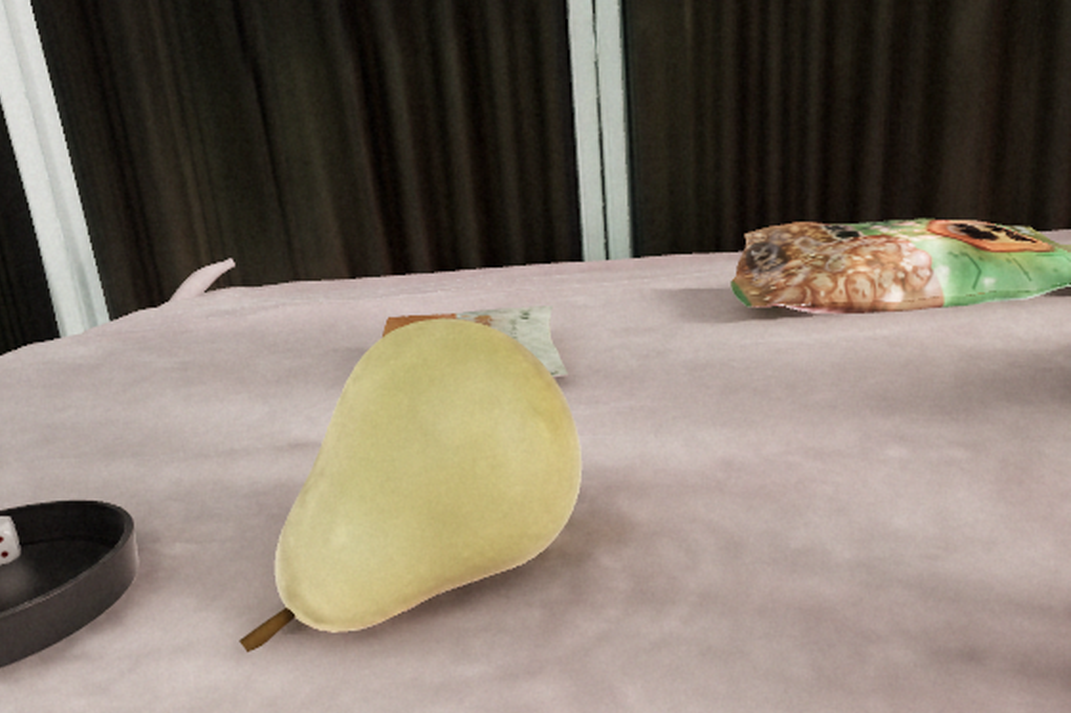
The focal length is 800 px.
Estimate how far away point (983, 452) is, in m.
0.25
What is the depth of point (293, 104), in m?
0.82
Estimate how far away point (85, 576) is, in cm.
21.1
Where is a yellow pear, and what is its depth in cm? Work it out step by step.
Location: (398, 517)
Edges: (313, 465), (531, 559)
Size in pixels = sqrt((531 - 313)**2 + (559 - 465)**2) = 237 px
True size ~ 6.2 cm
Depth = focal length * true size / size in pixels = 800 * 6.2 / 237 = 20.9 cm
